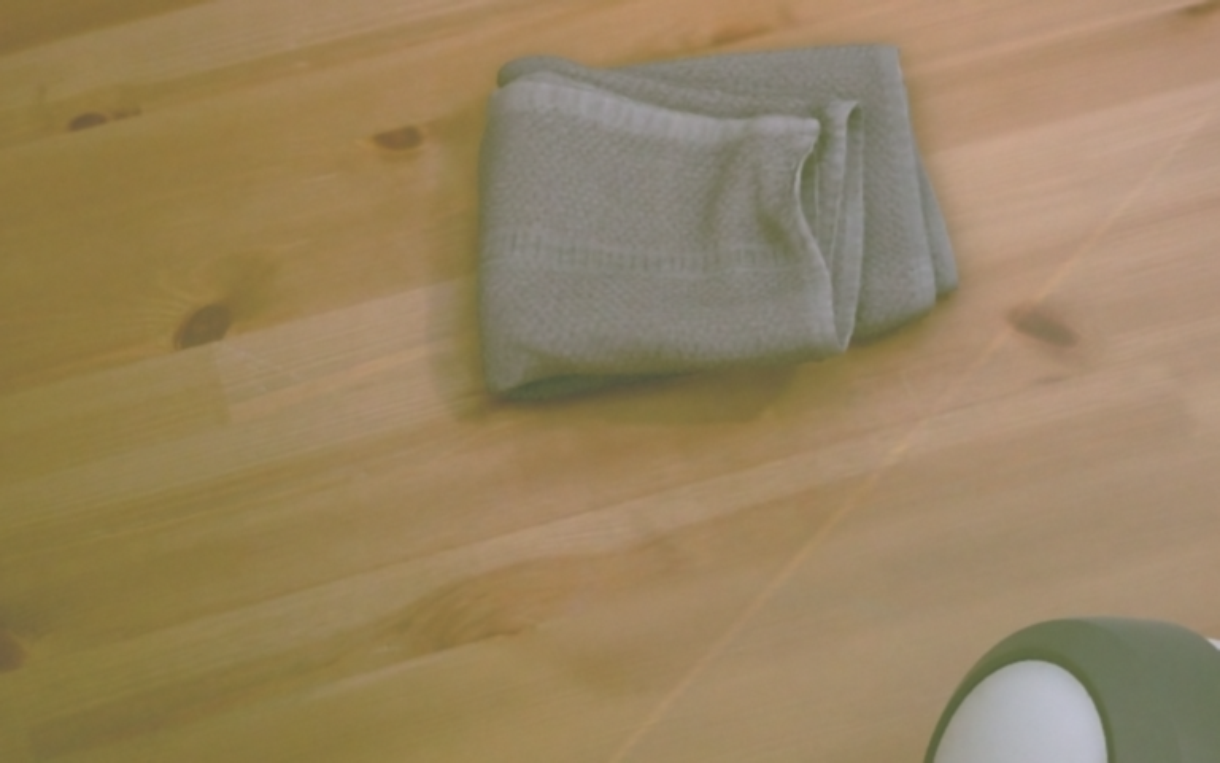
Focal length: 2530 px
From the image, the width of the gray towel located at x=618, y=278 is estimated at 225 mm.
